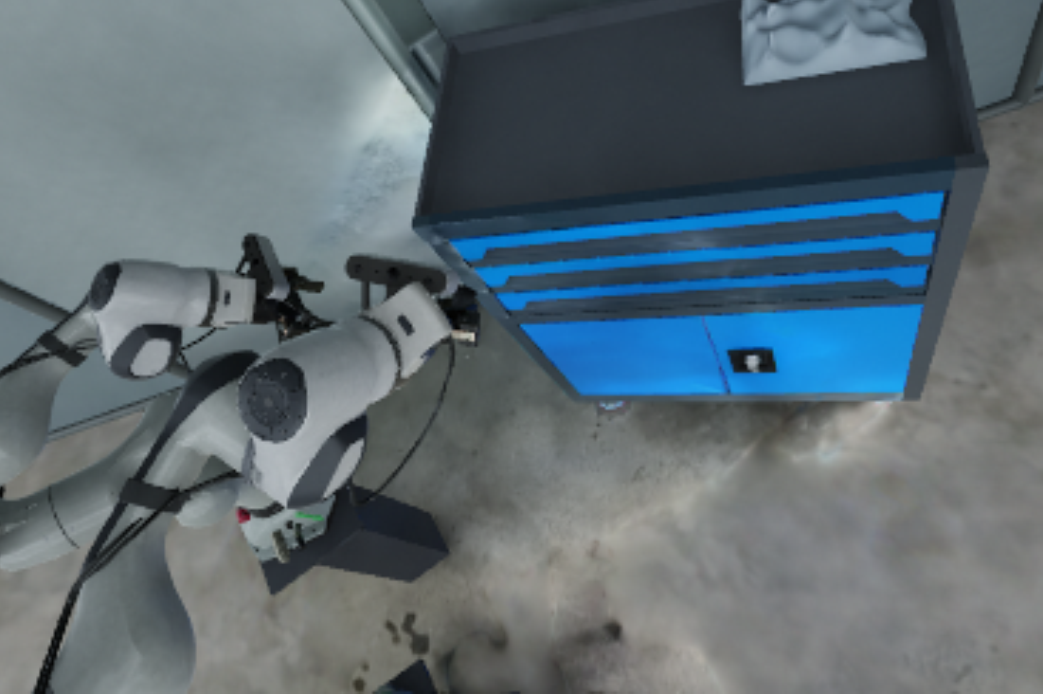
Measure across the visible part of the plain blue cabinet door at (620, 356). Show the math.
True size ≈ 35.2 cm
Edges: (551, 359), (715, 353)
Size in the image = sqrt((715 - 551)^2 + (359 - 353)^2) = 164 px
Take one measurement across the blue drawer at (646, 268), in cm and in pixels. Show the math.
True size ≈ 69.6 cm
Edges: (486, 281), (931, 247)
Size in the image = sqrt((931 - 486)^2 + (281 - 247)^2) = 446 px
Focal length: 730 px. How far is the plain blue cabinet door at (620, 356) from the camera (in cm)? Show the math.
Distance from the camera = focal length * true size / size in the image = 730 * 35.2 / 164 = 156.7 cm
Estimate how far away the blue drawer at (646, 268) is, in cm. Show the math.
Distance from the camera = focal length * true size / size in the image = 730 * 69.6 / 446 = 113.9 cm
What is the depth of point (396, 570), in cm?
181.9
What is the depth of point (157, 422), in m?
1.21
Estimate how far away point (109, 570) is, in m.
0.63
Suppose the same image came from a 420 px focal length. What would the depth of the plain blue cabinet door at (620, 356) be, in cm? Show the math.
Distance from the camera = focal length * true size / size in the image = 420 * 35.2 / 164 = 90.1 cm
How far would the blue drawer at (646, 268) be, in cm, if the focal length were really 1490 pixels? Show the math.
Distance from the camera = focal length * true size / size in the image = 1490 * 69.6 / 446 = 232.5 cm
